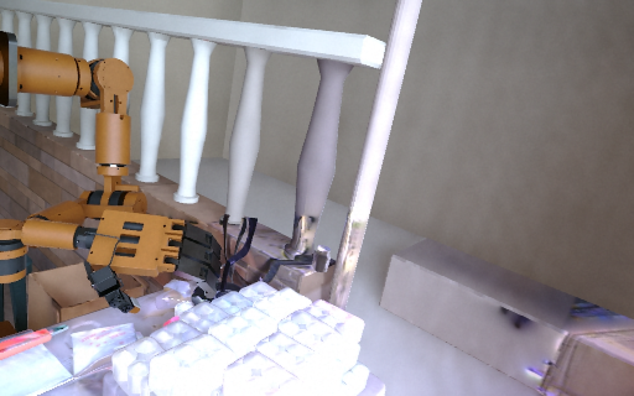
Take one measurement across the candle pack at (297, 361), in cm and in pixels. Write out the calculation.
Actual size ≈ 11.6 cm
Edges: (268, 335), (321, 382)
Apparent size = √((321 - 268)² + (382 - 335)²) = 71 px
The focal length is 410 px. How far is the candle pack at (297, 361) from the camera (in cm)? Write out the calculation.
Depth = focal length × actual size / apparent size = 410 × 11.6 / 71 = 67.0 cm
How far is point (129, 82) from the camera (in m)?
1.066
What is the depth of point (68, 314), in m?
1.183
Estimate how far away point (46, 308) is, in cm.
122.7
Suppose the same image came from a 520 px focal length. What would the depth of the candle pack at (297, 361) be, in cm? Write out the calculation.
Depth = focal length × actual size / apparent size = 520 × 11.6 / 71 = 85.0 cm
